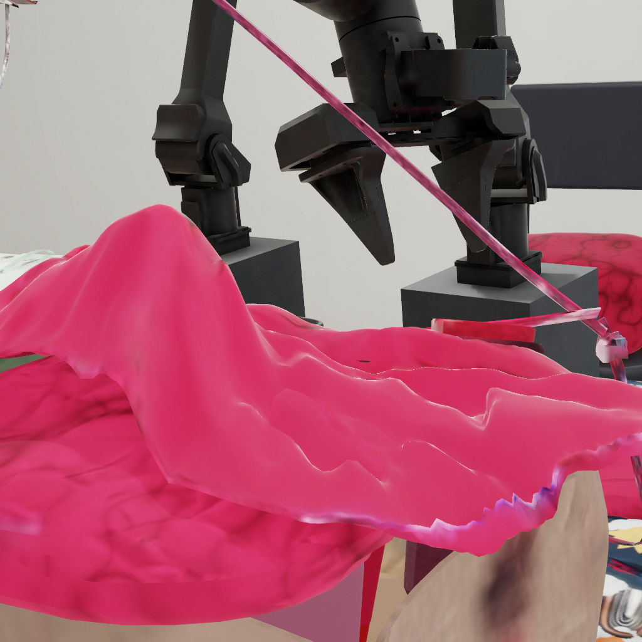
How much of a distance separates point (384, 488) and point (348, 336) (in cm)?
15.5

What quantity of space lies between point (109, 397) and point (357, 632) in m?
0.122

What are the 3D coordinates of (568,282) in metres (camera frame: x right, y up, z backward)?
(0.234, 0.037, -1.128)

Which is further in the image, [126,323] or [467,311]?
[467,311]

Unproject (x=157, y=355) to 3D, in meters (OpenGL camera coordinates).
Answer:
(-0.056, -0.012, -0.407)

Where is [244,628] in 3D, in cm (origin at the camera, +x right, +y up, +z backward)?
(-2.4, -9.7, -37.7)

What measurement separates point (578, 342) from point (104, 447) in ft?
2.709

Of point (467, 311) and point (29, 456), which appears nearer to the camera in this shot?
point (29, 456)

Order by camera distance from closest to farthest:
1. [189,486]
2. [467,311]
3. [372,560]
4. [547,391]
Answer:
[189,486] → [547,391] → [372,560] → [467,311]

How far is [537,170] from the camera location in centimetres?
110.0

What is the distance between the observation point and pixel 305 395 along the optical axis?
431mm

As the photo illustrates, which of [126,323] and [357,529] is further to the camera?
[126,323]

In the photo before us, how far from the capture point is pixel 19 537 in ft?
1.175

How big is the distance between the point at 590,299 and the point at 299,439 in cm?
81.8

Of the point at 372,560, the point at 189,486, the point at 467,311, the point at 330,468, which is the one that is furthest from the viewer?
the point at 467,311

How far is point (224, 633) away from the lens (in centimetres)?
38.3

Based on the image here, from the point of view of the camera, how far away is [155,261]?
1.490ft

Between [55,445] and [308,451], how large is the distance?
87 millimetres

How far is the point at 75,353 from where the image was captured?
40.9 cm

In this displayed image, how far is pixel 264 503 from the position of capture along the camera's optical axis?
0.347 metres

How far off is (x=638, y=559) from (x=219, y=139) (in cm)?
84.1

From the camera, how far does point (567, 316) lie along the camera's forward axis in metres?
0.556

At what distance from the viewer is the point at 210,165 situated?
131.9 cm
